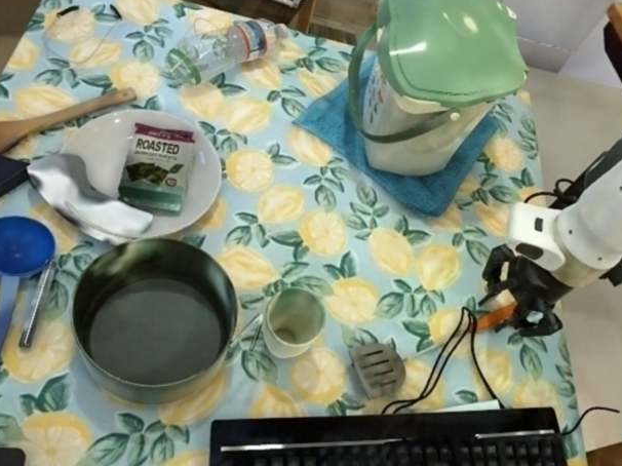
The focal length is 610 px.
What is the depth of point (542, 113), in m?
2.378
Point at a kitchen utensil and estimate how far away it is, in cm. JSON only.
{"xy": [387, 354], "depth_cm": 82.2}
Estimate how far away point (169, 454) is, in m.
0.692
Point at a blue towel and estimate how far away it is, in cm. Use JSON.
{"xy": [430, 191], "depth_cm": 101.2}
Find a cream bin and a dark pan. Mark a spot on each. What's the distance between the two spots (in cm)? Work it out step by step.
Cream bin: at (433, 77), depth ~ 82.8 cm
Dark pan: at (129, 342), depth ~ 74.5 cm
Gap across the image ~ 51.4 cm
Depth gap = 82.8 - 74.5 = 8.3 cm
Straight-line distance = sqrt(gap across the image**2 + depth gap**2) = sqrt(51.4**2 + 8.3**2) = 52.1 cm
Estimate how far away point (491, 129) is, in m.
1.135
